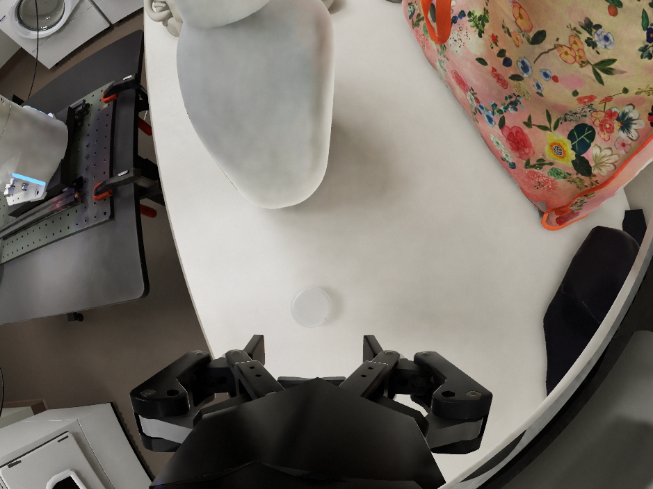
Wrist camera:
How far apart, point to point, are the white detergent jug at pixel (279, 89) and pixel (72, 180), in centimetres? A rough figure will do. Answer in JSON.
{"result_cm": 52}
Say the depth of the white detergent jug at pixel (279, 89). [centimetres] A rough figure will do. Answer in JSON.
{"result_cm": 15}
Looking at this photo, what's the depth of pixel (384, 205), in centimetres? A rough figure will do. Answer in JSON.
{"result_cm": 35}
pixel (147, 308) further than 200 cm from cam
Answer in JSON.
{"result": false}
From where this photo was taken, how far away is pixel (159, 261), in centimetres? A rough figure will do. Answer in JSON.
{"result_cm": 127}
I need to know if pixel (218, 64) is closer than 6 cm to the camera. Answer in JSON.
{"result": false}
